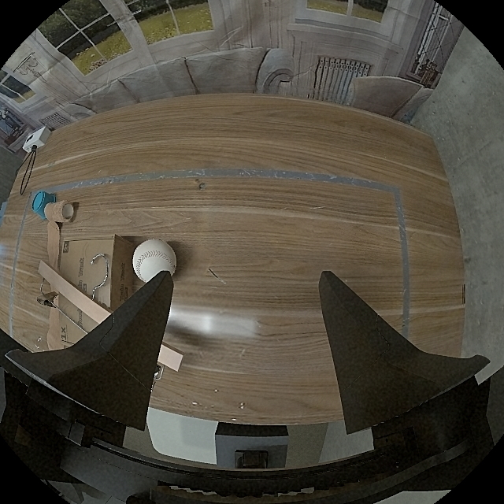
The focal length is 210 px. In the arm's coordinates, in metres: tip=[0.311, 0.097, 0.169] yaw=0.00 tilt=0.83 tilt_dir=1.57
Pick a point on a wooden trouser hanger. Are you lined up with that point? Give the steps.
Wooden trouser hanger: pixel (87, 305)
Spot straight below the gripper: (251, 290)
Offset right in the picture ≈ -0.263 m
Offset up in the picture ≈ -0.038 m
Picture right, in the arm's axes = (cos(yaw), sin(yaw)) = (cos(0.00), sin(0.00)) = (1.000, 0.000)
Picture up, in the arm's axes = (-sin(yaw), cos(yaw)) = (0.000, 1.000)
Move = offset right × picture right + offset up × picture up = -0.263 × (1.000, 0.000) + (-0.038) × (0.000, 1.000) = (-0.263, -0.038) m
Target = tip + move = (0.311, 0.097) + (-0.263, -0.038) = (0.048, 0.059) m
Distance to move = √((-0.263)² + (-0.038)²) = 0.266 m
Lined up (within 0.02 m)? 0.266 ≥ 0.02, so no
